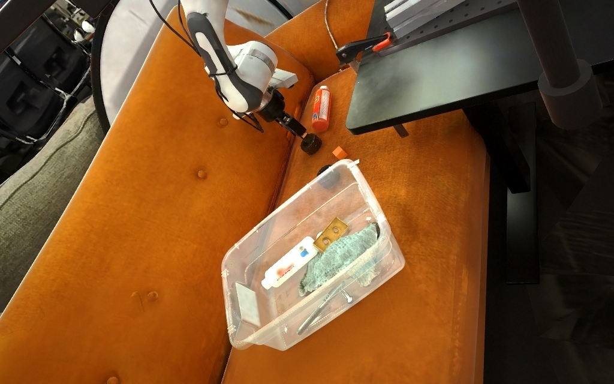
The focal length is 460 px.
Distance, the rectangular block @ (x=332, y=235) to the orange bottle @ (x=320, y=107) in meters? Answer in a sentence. I'd say 0.46 m.
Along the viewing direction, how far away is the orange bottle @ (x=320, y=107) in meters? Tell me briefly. Looks like 1.35 m.
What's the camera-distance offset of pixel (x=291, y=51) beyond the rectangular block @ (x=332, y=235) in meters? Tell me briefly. Approximately 0.49 m.
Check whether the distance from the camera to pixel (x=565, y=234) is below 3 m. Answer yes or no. yes
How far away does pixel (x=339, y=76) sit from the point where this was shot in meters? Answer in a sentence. That's 1.48 m.
